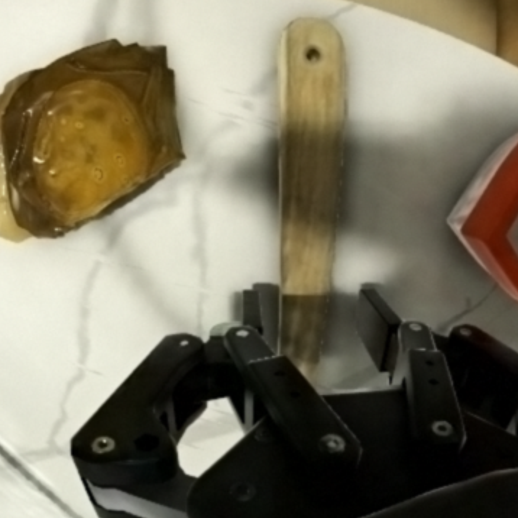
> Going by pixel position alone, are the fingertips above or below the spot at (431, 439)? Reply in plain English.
In the image, the fingertips are above the spot at (431, 439).
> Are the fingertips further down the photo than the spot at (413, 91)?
Yes.
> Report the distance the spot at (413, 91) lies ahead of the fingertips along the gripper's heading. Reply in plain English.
The spot at (413, 91): 1.3 centimeters.
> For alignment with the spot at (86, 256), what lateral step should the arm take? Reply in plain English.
Just about 10.7 centimeters left.
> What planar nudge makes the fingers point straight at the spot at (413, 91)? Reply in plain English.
Go 5.0 centimeters right and 10.1 centimeters up.
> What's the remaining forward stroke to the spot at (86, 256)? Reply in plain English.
1.1 centimeters along the approach axis.
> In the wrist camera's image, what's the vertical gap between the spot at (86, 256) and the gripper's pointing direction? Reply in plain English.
Roughly 2.0 centimeters up.
